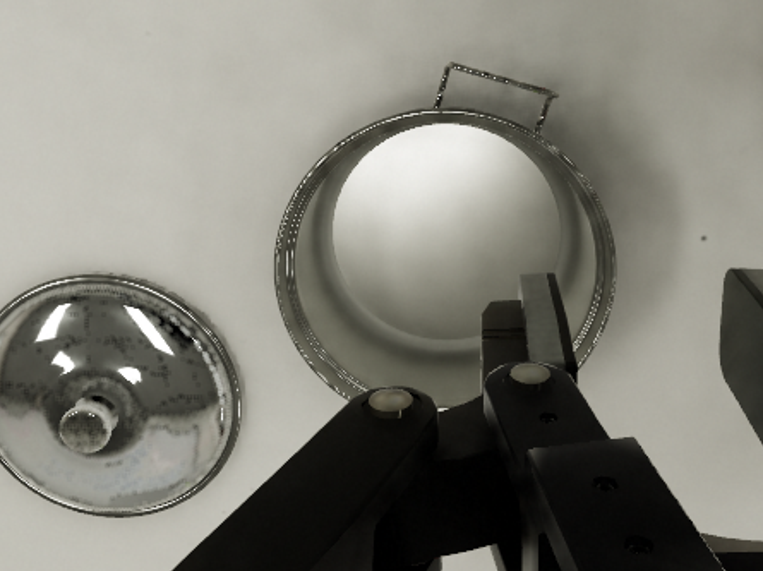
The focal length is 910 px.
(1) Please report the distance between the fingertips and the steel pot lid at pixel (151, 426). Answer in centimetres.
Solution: 20 cm
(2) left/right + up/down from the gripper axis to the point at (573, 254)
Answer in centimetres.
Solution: right 1 cm; down 4 cm
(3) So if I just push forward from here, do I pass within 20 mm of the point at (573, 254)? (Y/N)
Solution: N
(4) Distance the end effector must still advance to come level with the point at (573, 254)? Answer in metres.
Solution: 0.13 m
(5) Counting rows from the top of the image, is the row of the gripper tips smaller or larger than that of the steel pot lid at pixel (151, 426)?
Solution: smaller
